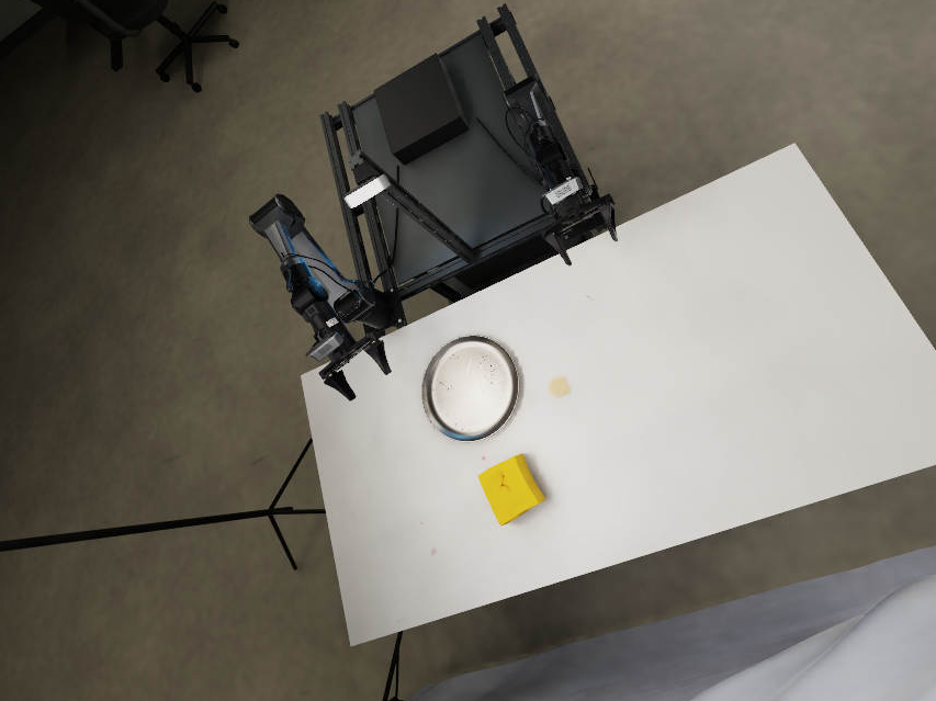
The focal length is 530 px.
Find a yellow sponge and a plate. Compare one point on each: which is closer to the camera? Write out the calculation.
Yellow sponge: pixel (511, 496), depth: about 115.0 cm
Plate: pixel (463, 386), depth: about 132.5 cm
Depths: 115.0 < 132.5
Closer: yellow sponge
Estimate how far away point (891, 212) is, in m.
1.756
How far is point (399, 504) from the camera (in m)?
1.305
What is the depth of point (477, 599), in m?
1.177
